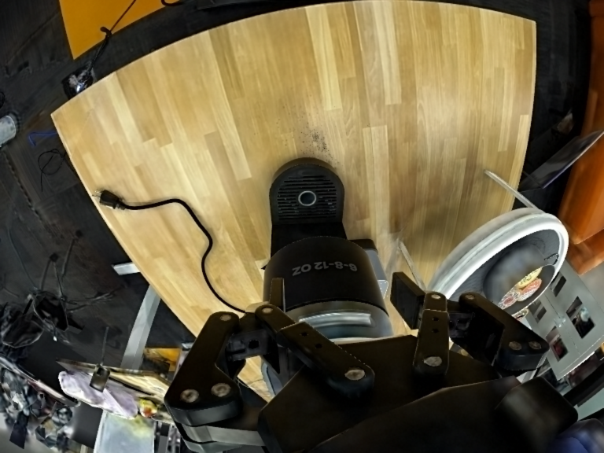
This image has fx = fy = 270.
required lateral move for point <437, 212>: right
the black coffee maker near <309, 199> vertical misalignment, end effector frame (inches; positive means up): +0.9
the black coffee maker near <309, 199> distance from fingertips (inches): 11.7
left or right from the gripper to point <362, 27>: right
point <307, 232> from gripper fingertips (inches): 10.5
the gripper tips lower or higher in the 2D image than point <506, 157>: lower
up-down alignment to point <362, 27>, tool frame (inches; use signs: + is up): +11.1
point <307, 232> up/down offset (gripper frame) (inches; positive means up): -1.1
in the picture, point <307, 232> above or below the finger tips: above
